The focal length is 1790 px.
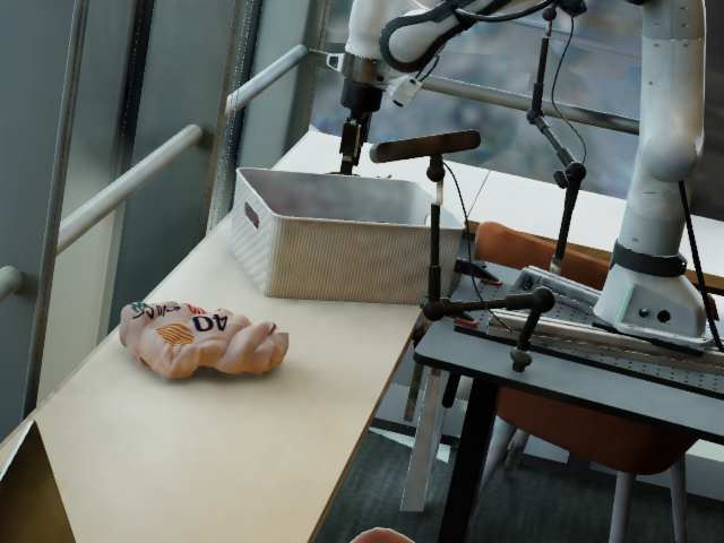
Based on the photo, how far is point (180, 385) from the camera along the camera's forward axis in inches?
110.37

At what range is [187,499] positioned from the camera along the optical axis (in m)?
2.437

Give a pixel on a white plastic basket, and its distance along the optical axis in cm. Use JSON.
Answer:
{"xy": [307, 213], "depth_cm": 352.0}

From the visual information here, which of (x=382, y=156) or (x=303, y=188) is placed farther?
(x=303, y=188)

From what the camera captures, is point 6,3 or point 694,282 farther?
point 694,282

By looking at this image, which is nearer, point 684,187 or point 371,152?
point 371,152

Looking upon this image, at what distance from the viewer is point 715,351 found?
3233 millimetres

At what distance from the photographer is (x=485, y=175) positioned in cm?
434.8

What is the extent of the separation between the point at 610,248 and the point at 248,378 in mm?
1315

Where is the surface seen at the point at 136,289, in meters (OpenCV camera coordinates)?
(-0.468, 0.036, 3.722)

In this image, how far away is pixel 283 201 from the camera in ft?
11.466

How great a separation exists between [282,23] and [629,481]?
57.75 inches

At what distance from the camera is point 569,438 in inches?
155.69

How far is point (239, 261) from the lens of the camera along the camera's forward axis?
134.42 inches

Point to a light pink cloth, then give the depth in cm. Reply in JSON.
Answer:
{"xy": [144, 328], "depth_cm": 282.6}

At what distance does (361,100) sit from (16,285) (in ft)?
2.895

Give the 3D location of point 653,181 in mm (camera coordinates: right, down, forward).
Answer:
(522, -161, 3219)

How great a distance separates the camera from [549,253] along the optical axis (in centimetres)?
374.9

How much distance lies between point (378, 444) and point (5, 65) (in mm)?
2232
